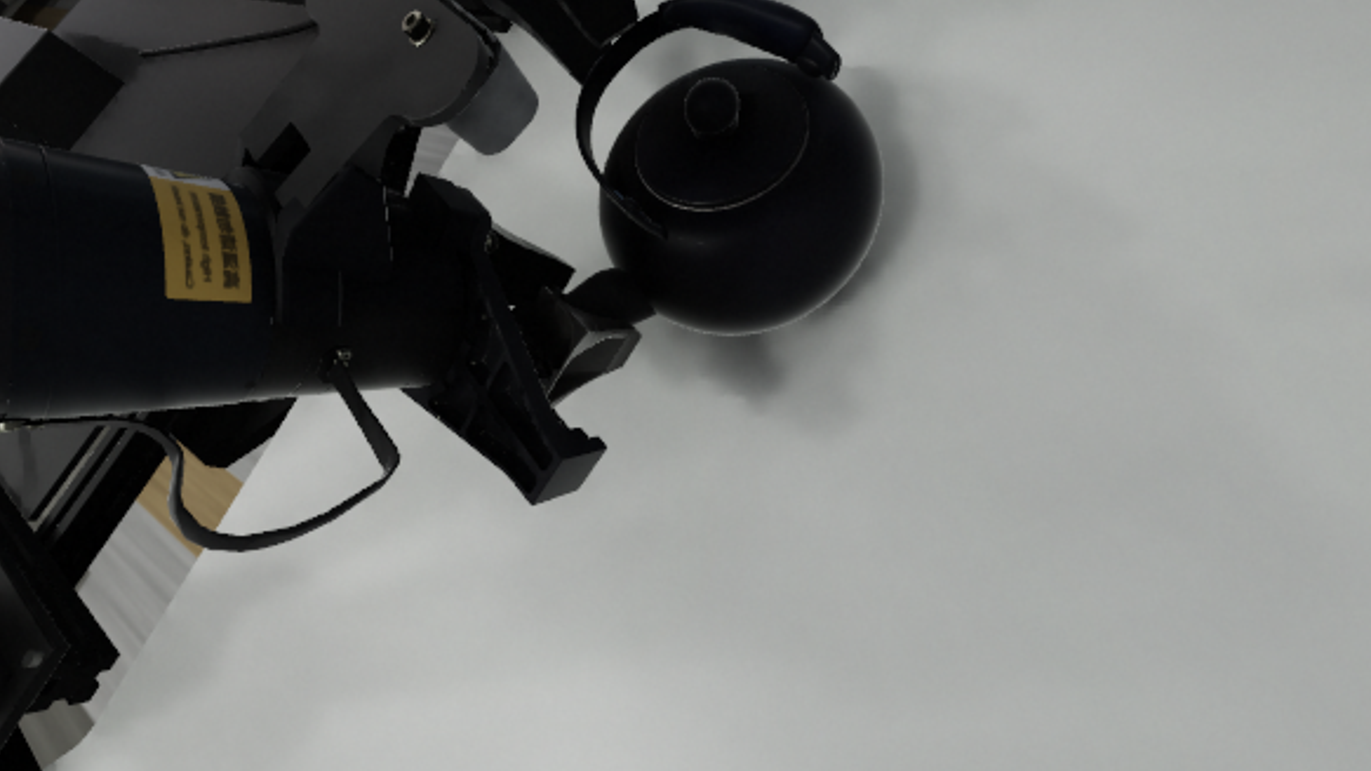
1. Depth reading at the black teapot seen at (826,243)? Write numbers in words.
Two hundred ten millimetres.
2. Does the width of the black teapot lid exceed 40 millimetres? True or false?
True.
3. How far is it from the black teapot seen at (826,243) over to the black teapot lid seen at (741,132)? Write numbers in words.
Fifty-six millimetres.
